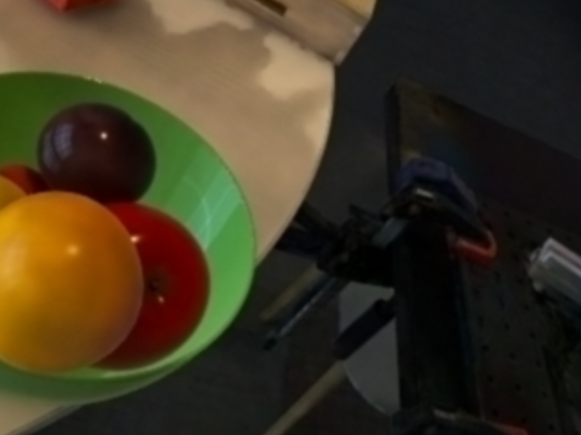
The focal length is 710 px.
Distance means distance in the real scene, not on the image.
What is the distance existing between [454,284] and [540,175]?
233mm

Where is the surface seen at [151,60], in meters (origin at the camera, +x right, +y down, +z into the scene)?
(-0.097, -0.112, 0.503)

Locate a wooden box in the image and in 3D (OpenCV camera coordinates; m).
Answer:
(326, 15), at (0.030, -0.168, 0.576)

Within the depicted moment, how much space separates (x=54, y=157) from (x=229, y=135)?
190 mm

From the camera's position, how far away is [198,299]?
31.0cm

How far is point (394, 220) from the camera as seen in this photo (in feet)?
1.870

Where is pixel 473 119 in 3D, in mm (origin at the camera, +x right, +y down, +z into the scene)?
(195, -104, 733)

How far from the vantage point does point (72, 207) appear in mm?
248

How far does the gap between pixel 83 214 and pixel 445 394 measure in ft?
1.085

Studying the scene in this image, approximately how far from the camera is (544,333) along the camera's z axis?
1.841 ft

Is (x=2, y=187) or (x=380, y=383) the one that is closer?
(x=2, y=187)

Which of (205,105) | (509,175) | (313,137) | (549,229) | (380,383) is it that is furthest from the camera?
(380,383)

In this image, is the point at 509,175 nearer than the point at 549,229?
No

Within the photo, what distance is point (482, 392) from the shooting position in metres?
0.494

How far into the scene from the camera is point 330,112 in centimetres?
56.2

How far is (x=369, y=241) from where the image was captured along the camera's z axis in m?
0.595

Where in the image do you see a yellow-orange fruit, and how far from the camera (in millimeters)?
(74, 275), 232 millimeters

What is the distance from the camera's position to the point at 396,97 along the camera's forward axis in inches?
27.13
